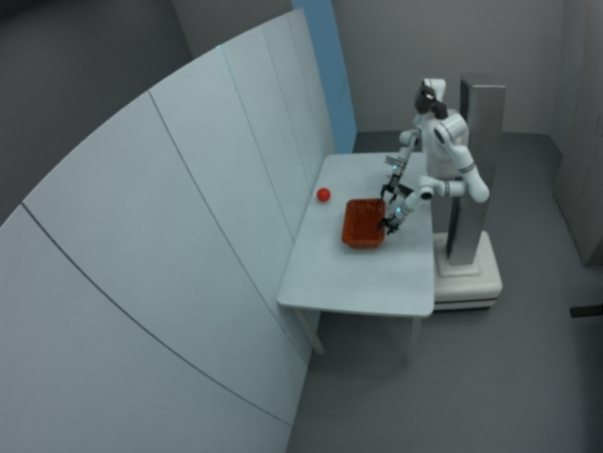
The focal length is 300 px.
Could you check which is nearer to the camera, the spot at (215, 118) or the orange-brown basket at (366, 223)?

The spot at (215, 118).

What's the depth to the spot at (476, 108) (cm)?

99.9 cm.

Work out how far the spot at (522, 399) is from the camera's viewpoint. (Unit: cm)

125.6 cm.

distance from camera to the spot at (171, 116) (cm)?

71.0 cm.

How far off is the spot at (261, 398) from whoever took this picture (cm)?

118.6 cm.

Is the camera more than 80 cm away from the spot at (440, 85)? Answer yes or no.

Yes.

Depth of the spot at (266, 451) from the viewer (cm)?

119.9 cm.

